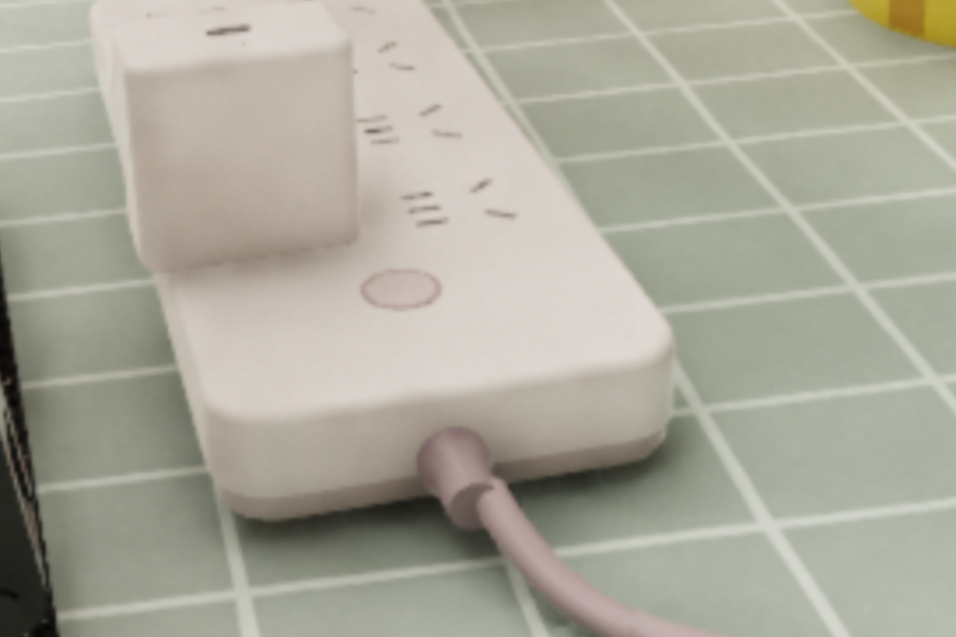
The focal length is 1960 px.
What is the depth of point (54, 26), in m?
0.607
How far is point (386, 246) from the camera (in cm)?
40.1
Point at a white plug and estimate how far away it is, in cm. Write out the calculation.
Location: (225, 155)
Opposite edges: (228, 10), (253, 258)
Span in the image = √((253 - 228)² + (258 - 10)²) = 249 px
Physical span ≈ 5.1 cm
Distance from the camera = focal length × physical span / span in the image = 1960 × 5.1 / 249 = 40.1 cm
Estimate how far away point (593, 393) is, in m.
0.356
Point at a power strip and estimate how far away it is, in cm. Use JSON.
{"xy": [278, 379], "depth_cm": 35.6}
